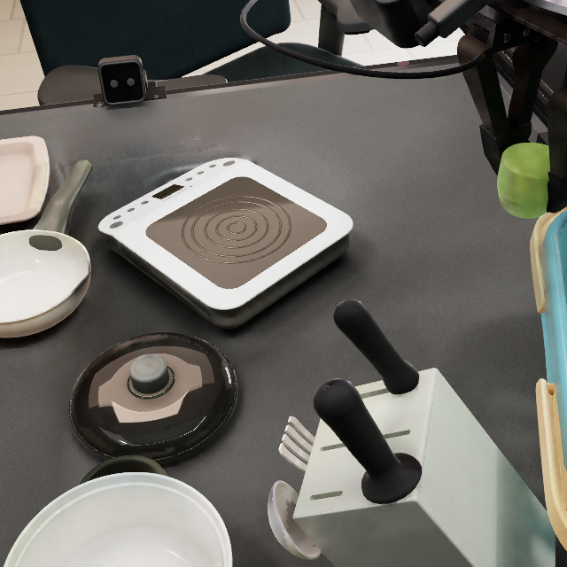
Is the white toy cooker at (278, 235) at less than 140cm from the camera? (yes/no)
=> Yes
From the camera, how far is the white pan at (36, 261) (cm)?
=> 64.7cm
How far does the camera sit from the black pot lid at (176, 415) (cm)?
=> 50.3cm
Say the depth of the toy knife at (393, 379). Use cm.
=> 36.5cm
Checking: how far is the white pan at (36, 261) from the black-handled utensil at (392, 473) (cm)?
=> 42.3cm
